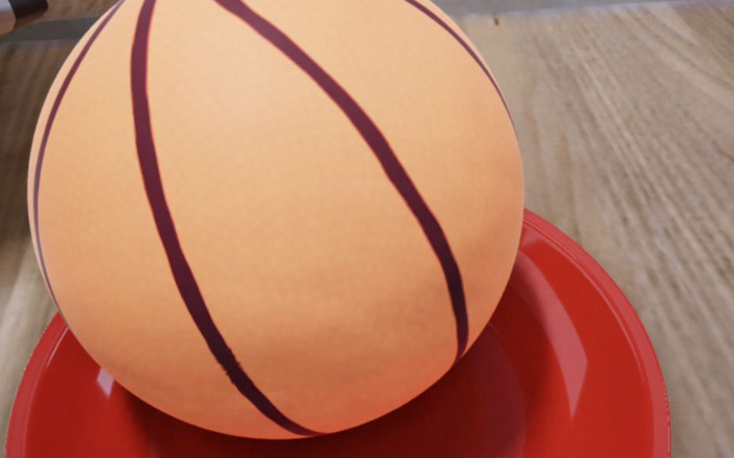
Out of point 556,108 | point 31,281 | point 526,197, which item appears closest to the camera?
point 31,281

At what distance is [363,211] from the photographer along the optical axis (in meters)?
0.133

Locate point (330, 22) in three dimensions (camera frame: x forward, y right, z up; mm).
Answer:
(139, -7, 38)

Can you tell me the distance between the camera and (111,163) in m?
0.135

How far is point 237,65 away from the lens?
0.133 m

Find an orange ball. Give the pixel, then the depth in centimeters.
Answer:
(302, 162), 13.0 centimeters

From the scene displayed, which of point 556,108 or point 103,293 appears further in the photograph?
point 556,108

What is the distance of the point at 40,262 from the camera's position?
0.158 metres

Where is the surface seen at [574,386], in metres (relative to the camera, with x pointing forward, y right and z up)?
(0.202, 0.056, -0.042)

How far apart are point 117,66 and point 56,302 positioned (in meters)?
0.053

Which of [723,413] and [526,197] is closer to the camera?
[723,413]

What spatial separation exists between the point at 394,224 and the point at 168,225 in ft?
0.130

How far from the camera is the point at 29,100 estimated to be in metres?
0.328

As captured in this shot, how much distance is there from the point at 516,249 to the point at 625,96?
175 millimetres

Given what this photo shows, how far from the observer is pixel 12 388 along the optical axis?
0.219 meters

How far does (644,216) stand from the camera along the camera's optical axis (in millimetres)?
263

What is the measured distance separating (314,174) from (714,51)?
0.913 ft

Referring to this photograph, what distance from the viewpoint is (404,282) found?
13.9 centimetres
